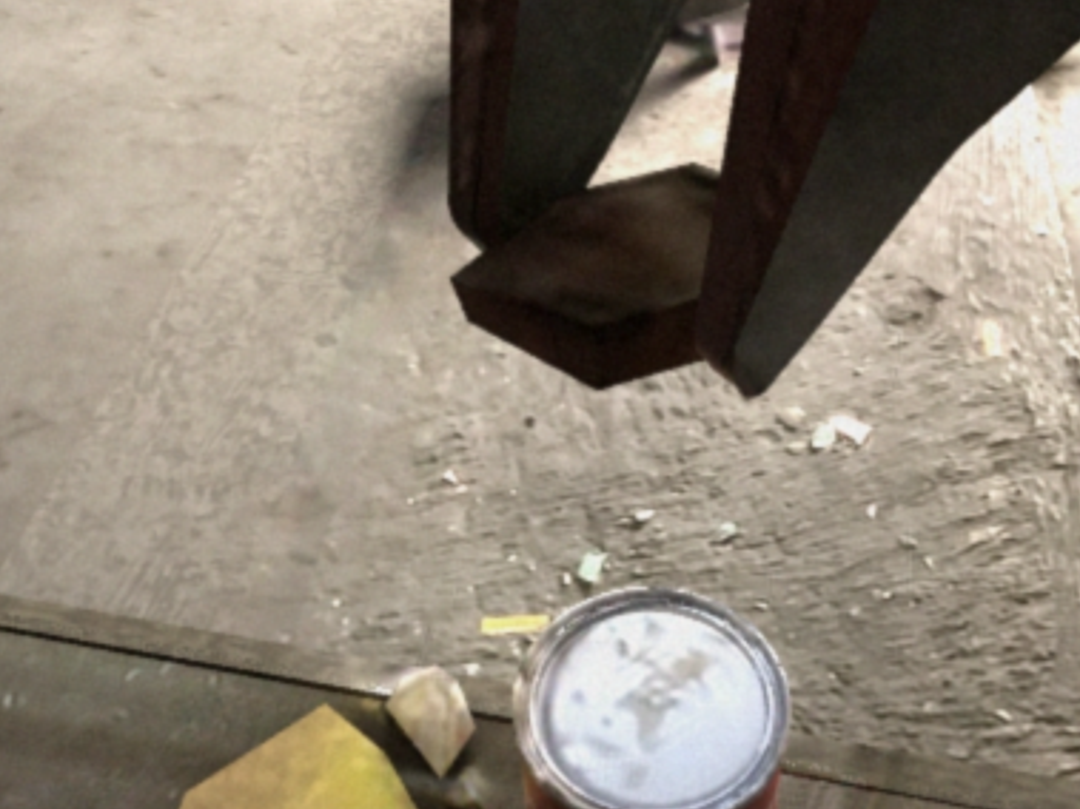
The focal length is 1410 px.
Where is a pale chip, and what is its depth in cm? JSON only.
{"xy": [440, 705], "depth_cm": 42.8}
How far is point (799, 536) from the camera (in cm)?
133.4
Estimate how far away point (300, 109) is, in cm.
202.6
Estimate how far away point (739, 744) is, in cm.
35.3
